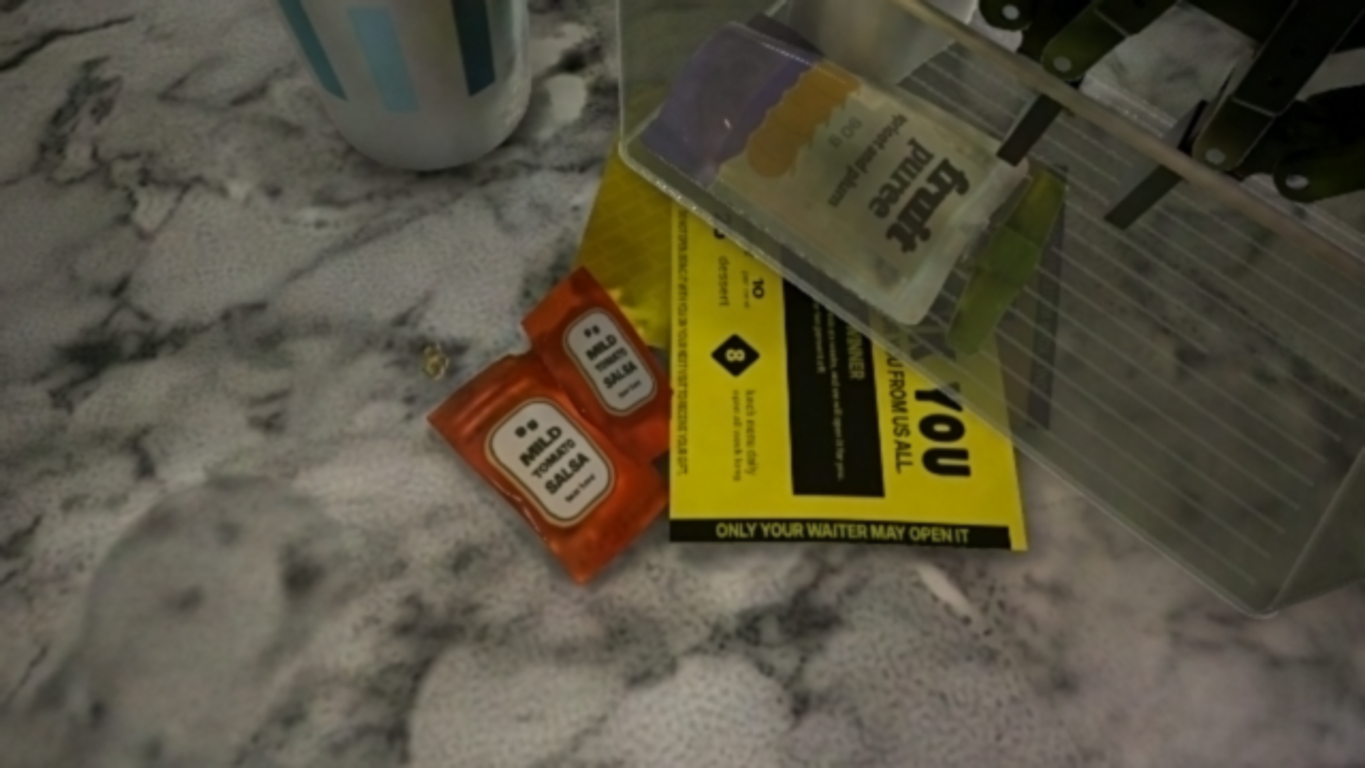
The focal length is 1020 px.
The real-world width of the sachet at pixel (617,402) is close to 3.0 centimeters.
The breadth of the sauce packet at pixel (596,510) is about 3.2 centimeters.
In camera coordinates, the yellow packet at pixel (813,421) has a depth of 30.5 centimeters.
